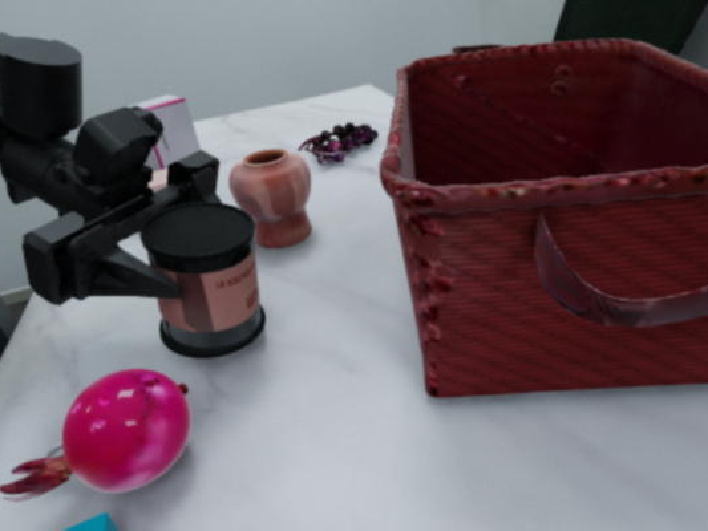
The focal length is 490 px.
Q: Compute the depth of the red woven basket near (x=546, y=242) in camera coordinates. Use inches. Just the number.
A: 9.5
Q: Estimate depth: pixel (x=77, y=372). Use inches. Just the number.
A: 18.0
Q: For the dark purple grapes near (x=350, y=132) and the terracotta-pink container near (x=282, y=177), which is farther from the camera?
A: dark purple grapes
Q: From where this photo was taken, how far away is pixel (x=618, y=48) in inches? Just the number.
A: 20.4
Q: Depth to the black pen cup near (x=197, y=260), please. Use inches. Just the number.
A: 14.4
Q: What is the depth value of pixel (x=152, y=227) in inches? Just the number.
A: 15.6
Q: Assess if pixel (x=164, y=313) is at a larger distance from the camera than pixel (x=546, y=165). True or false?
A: false
